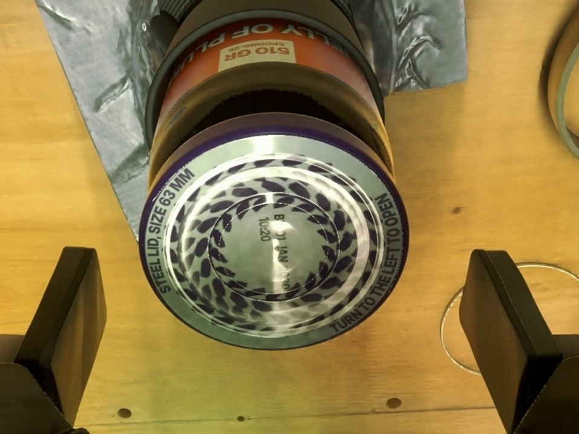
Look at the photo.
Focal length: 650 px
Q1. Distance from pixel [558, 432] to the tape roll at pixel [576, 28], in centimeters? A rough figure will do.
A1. Roughly 20 cm.

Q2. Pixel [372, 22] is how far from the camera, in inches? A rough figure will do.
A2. Roughly 10 in.

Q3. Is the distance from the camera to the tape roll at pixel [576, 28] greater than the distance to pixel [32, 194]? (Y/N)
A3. N.

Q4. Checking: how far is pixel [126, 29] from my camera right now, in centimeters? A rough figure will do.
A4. Roughly 26 cm.

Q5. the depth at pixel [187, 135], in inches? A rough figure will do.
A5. Roughly 6 in.

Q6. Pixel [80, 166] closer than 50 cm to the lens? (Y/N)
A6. Y.

